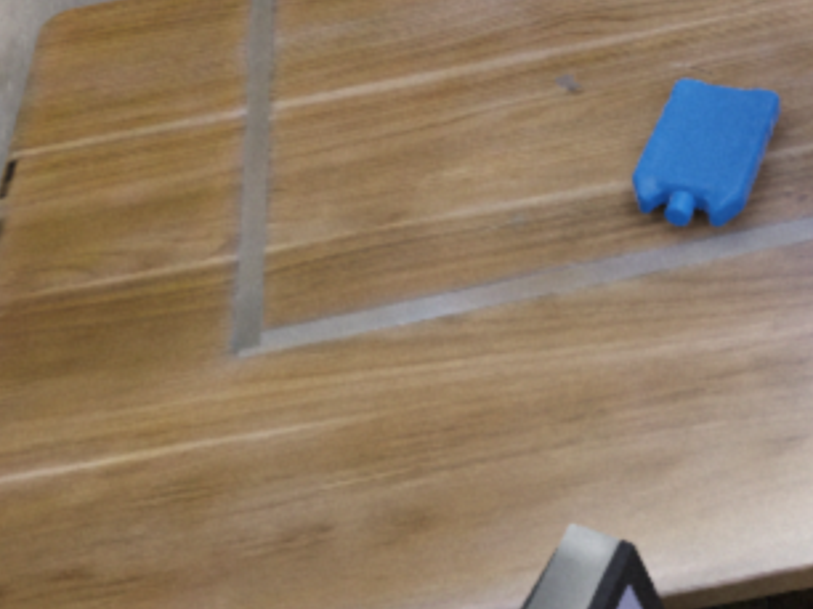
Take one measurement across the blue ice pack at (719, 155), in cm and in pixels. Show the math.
True span ~ 8.9 cm
Endpoints: (654, 131), (757, 170)
Span in the image = sqrt((757 - 654)**2 + (170 - 131)**2) = 110 px
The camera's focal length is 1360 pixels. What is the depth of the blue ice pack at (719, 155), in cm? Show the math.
Distance = focal length * true span / span in the image = 1360 * 8.9 / 110 = 110.0 cm
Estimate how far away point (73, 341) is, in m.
1.027
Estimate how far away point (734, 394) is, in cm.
90.6
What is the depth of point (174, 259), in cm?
107.3
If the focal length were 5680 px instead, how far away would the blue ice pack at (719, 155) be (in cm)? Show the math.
Distance = focal length * true span / span in the image = 5680 * 8.9 / 110 = 459.6 cm
